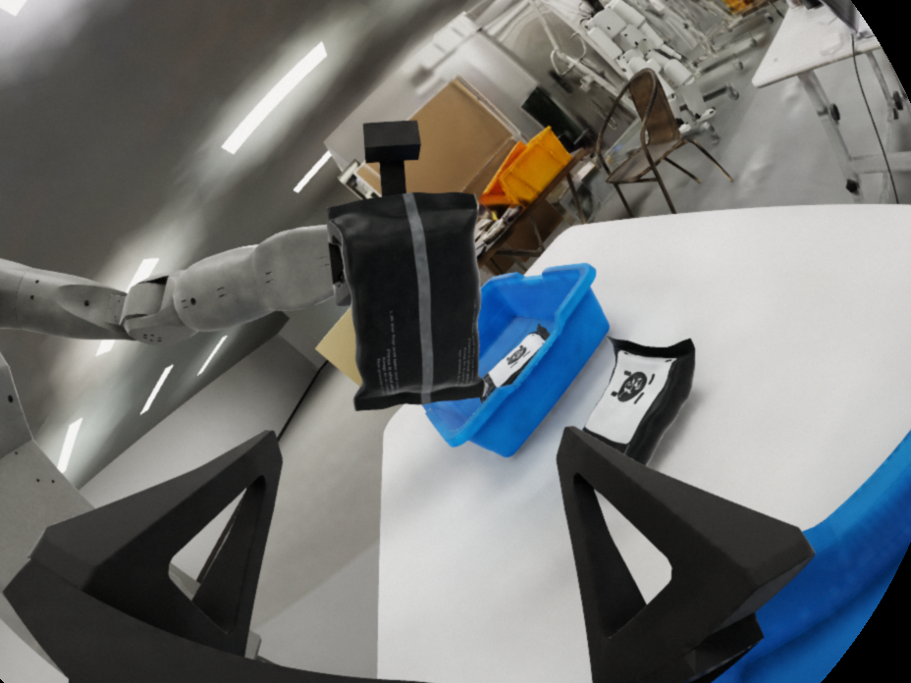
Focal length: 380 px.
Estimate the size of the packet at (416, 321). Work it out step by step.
Physical span ≈ 12.5 cm
Endpoints: (401, 194), (427, 404)
Span in the image = √((427 - 401)² + (404 - 194)²) = 212 px
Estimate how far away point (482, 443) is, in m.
0.36
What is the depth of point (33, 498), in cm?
23.4
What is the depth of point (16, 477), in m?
0.23
